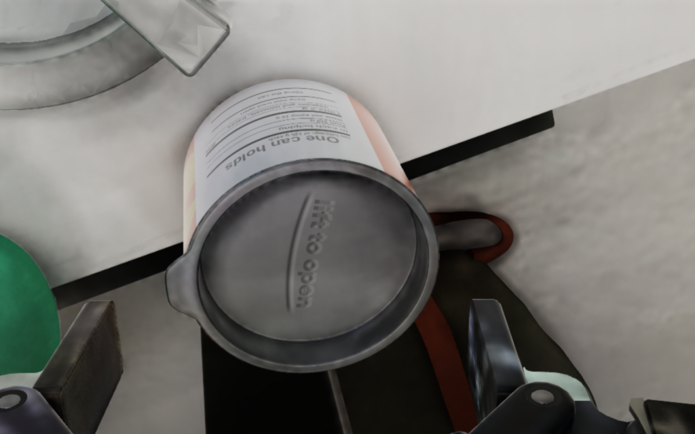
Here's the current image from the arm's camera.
1. Can you tell how far the tin can at (211, 164) is from the camera?
A. 0.09 m B. 0.20 m C. 0.91 m D. 0.43 m
B
2. the depth at point (165, 112)?
A. 0.15 m B. 0.23 m
B
3. From where this photo was taken, how far away is point (159, 262)?
A. 0.39 m B. 0.73 m
B
